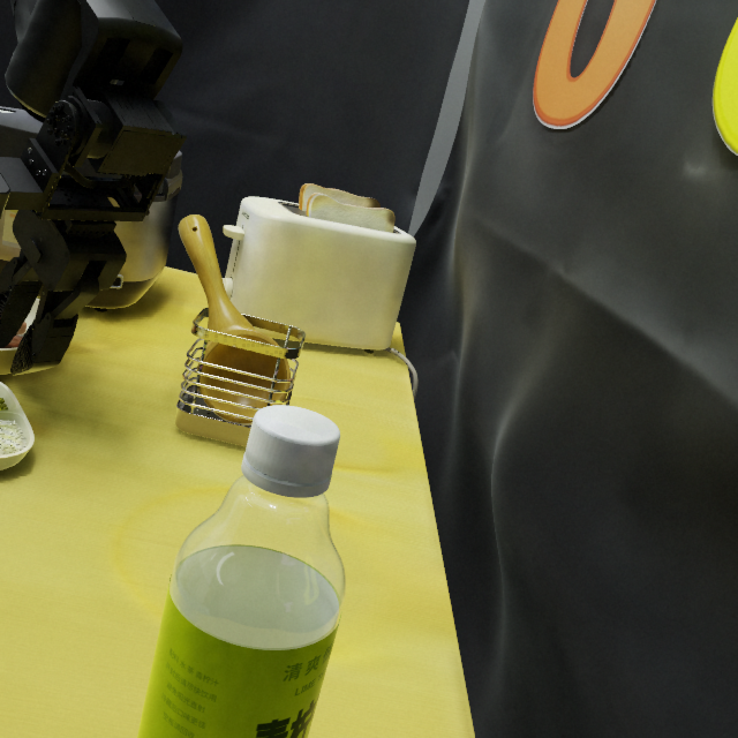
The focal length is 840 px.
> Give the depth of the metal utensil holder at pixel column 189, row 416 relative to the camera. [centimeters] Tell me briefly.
The depth is 75.6 cm.
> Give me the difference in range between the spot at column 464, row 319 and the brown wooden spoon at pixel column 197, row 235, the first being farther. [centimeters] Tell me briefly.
Close to 51.5 cm.
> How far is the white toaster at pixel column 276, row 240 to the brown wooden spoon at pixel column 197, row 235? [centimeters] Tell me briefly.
Roughly 24.8 cm in a straight line.
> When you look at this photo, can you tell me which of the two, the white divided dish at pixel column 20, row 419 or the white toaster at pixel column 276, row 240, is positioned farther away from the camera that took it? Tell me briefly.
The white toaster is further.
